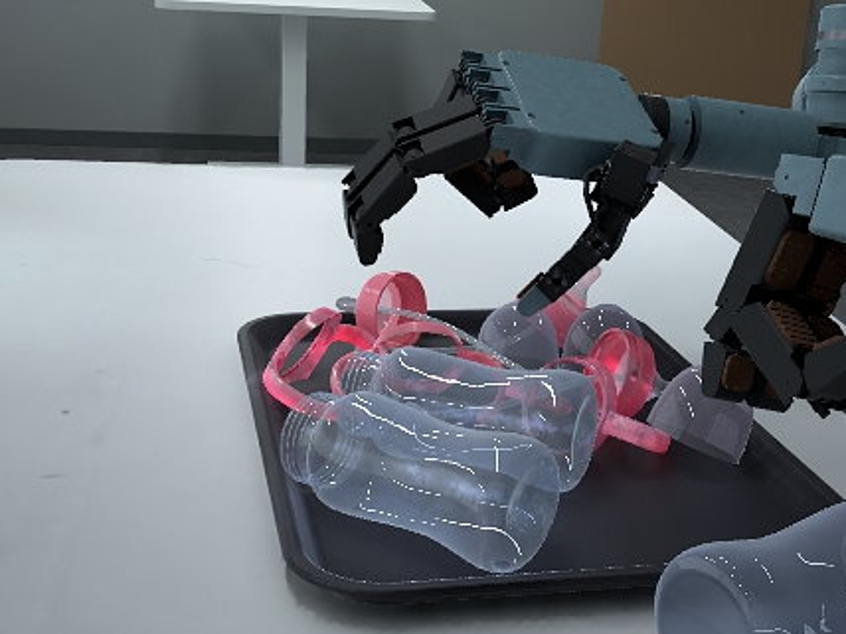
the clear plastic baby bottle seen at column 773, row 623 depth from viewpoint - 515 mm
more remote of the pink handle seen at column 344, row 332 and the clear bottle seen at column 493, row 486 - The pink handle
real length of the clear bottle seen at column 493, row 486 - 152 mm
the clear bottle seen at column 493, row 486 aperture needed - 58 mm
